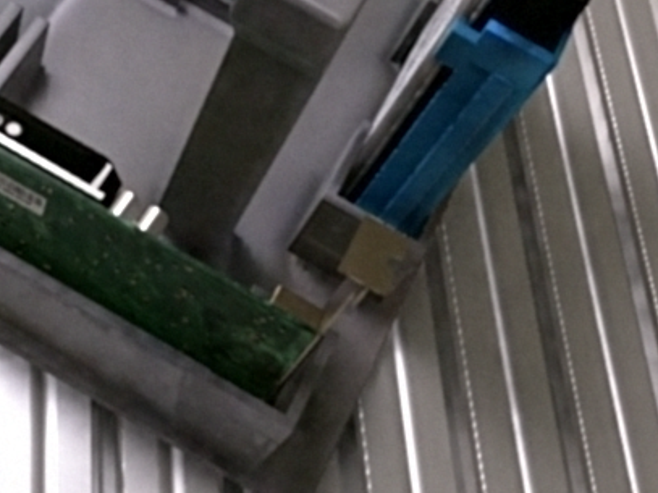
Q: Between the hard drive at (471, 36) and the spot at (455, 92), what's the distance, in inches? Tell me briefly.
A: About 0.9 inches, straight-line.
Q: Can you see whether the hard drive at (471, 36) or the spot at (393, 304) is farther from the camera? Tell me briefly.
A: Probably the spot at (393, 304).
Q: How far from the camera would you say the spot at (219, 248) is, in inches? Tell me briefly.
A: Around 15.7 inches.
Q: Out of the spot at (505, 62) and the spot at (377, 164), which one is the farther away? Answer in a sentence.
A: My answer is the spot at (377, 164).
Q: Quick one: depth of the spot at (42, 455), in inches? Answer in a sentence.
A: The spot at (42, 455) sits about 14.4 inches away.
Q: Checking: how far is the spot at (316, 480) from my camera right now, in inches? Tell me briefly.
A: Roughly 15.1 inches from the viewpoint.
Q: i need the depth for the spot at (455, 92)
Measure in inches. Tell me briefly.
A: 13.2 inches.
